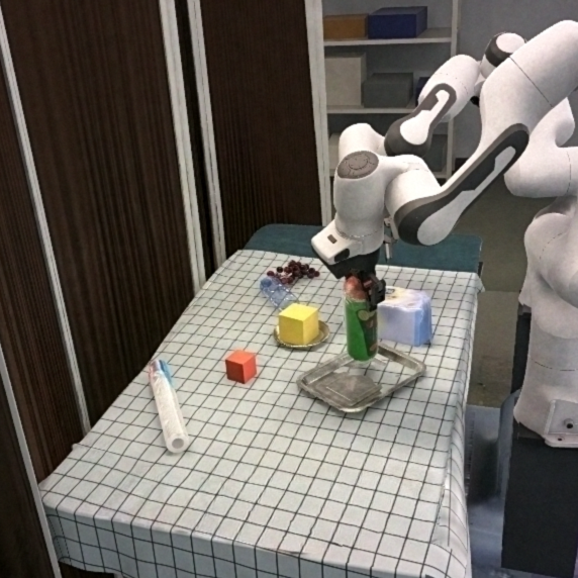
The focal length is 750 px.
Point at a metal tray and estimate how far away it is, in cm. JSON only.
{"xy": [347, 398], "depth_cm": 156.7}
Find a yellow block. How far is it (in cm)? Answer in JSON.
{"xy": [303, 327], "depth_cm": 174.6}
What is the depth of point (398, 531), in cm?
122.4
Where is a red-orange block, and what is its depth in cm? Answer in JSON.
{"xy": [245, 367], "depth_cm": 163.5}
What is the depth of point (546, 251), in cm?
128.6
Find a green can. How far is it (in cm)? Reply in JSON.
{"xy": [368, 339], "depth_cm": 155.4}
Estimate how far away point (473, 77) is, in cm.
184.1
